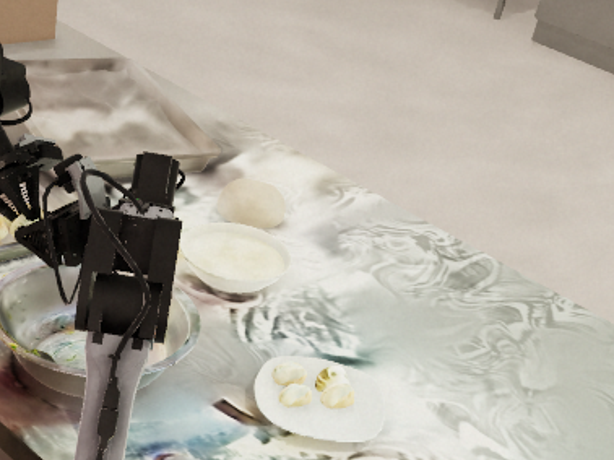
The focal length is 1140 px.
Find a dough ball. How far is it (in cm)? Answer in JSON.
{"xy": [254, 210], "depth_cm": 198.9}
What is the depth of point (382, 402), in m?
1.599
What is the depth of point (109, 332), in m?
1.135
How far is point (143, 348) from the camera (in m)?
1.115
